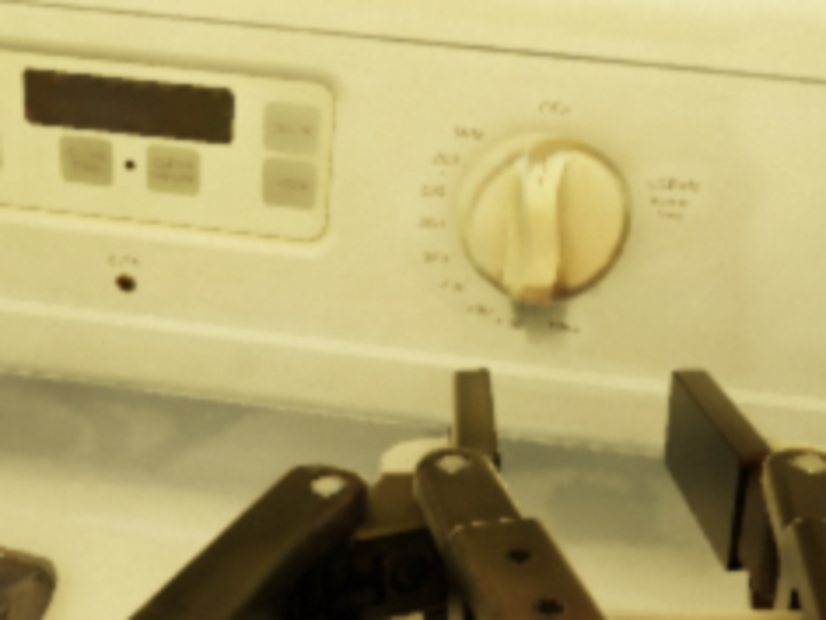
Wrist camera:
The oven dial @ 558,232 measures 0.05m across.
